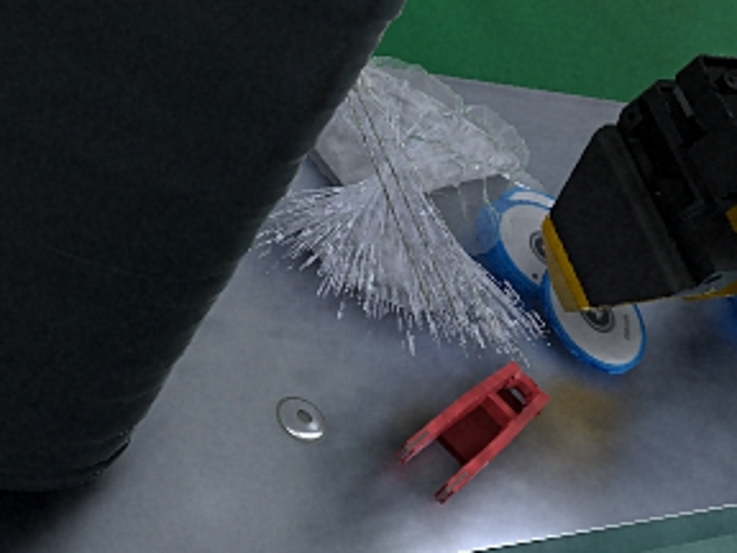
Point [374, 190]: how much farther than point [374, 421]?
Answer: About 6.2 cm.
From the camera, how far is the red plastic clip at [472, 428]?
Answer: About 39.7 cm.
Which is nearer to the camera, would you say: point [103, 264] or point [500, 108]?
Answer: Point [103, 264].
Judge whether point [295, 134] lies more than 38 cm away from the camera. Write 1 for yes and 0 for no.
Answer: 0
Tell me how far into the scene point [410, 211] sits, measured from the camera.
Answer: About 43.4 cm.
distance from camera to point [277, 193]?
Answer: About 24.2 cm.
